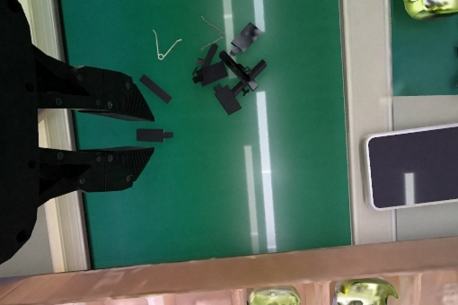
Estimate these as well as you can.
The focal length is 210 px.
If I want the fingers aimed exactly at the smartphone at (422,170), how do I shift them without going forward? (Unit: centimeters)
The alignment correction needed for the smartphone at (422,170) in the gripper's frame is 27.8cm right and 3.7cm down.

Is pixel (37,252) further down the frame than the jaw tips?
Yes.

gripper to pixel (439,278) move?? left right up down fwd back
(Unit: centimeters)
For the jaws to reach pixel (439,278), they need to travel 30.7cm right, 15.2cm down and 2.2cm forward.

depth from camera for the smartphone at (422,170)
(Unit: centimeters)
The smartphone at (422,170) has a depth from the camera of 20.6cm.

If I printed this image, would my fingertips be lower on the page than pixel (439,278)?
No.

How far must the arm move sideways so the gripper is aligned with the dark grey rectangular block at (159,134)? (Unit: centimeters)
The horizontal offset in the image from the tool tip to the dark grey rectangular block at (159,134) is 1.0cm right.

